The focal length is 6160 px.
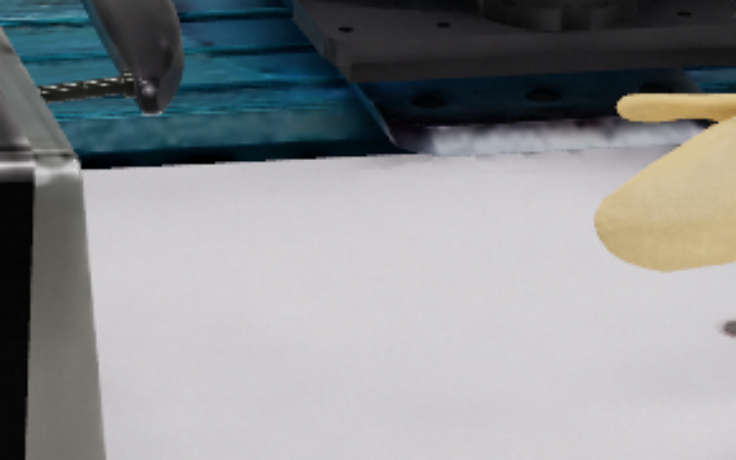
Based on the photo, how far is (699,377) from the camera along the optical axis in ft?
7.304

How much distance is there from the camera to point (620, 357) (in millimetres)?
2242

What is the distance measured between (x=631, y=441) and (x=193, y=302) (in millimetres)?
199

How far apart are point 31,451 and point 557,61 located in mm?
635

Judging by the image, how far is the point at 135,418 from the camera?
217.0cm

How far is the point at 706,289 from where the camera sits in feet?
7.584

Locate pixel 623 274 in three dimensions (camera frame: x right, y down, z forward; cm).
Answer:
(9.6, 1.7, 232.4)

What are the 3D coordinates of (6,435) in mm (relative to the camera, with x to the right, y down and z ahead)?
(-108, 62, 1846)

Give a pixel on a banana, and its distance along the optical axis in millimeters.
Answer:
(711, 185), 2104 millimeters

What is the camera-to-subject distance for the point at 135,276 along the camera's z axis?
2301mm

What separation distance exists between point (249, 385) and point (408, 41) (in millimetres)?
261

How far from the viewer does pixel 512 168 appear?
7.975 ft

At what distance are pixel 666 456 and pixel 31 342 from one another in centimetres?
38.0

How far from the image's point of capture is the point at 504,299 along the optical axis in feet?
7.525

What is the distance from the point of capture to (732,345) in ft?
7.409
